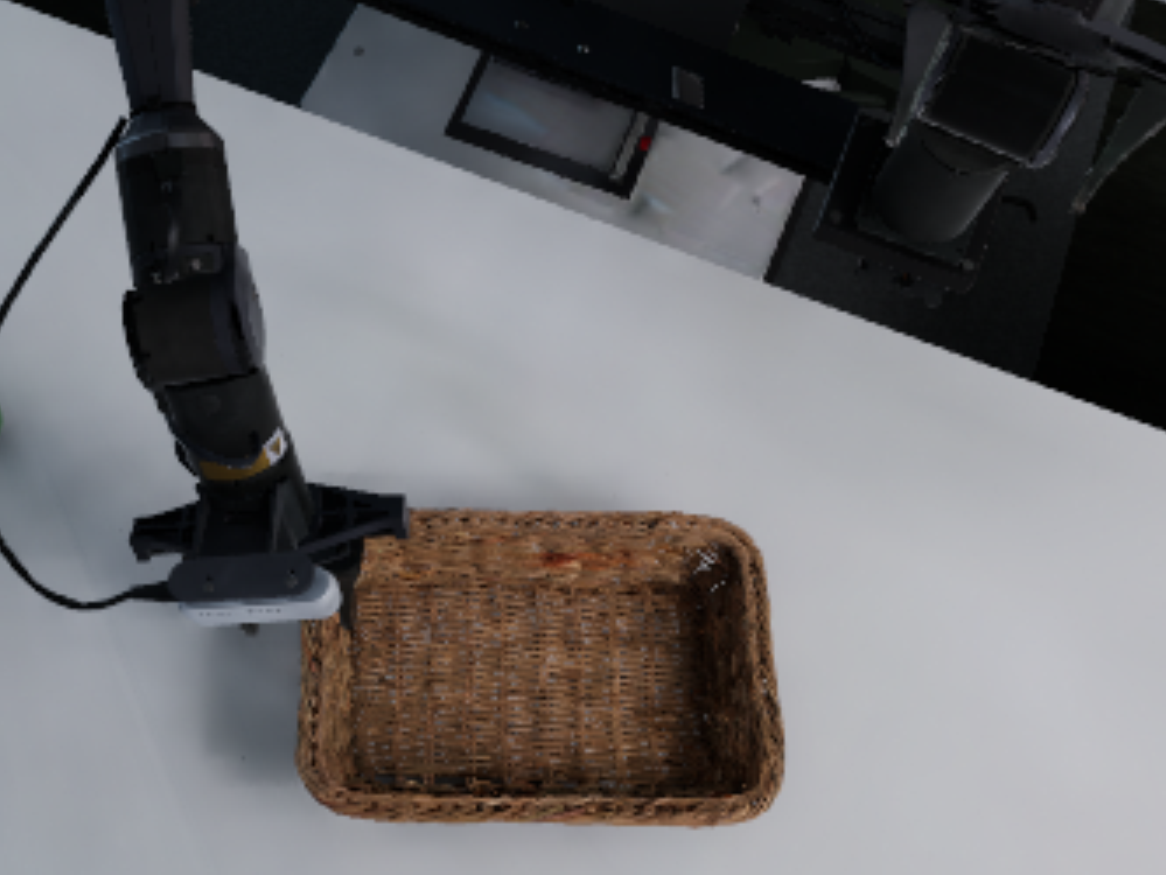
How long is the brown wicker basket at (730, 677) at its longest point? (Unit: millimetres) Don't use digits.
Two hundred ninety-nine millimetres.
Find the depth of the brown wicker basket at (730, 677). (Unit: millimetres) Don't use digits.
Nine hundred thirty-four millimetres.
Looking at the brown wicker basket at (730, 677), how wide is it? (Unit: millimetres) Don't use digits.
Two hundred one millimetres.
